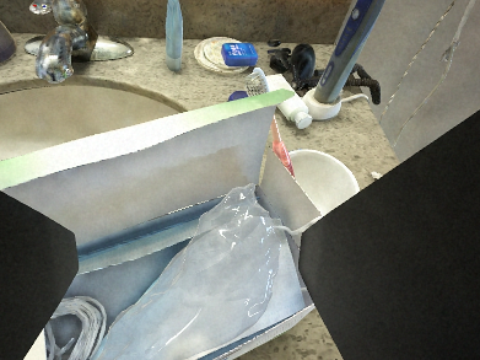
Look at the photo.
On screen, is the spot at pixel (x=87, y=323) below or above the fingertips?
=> below
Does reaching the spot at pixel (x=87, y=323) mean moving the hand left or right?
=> left
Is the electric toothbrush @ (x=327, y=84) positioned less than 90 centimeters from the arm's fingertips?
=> yes
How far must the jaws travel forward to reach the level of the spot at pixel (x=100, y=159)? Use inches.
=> 2.5 inches
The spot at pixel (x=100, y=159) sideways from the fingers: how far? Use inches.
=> left: 1.7 inches
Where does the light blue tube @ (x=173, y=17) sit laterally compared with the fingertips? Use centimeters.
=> left: 3.3 centimeters
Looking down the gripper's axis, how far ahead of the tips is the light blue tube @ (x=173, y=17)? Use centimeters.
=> 39.5 centimeters
